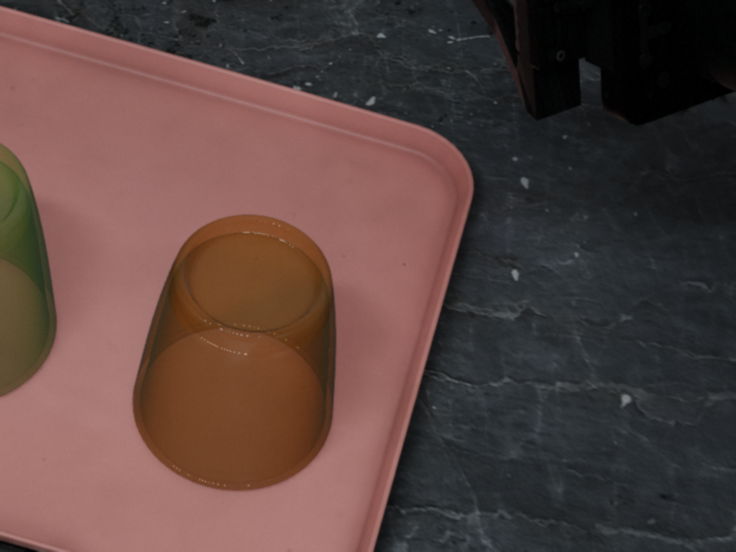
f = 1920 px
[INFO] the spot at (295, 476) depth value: 79.8 cm
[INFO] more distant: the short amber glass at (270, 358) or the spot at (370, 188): the spot at (370, 188)
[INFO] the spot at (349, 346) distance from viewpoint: 84.3 cm
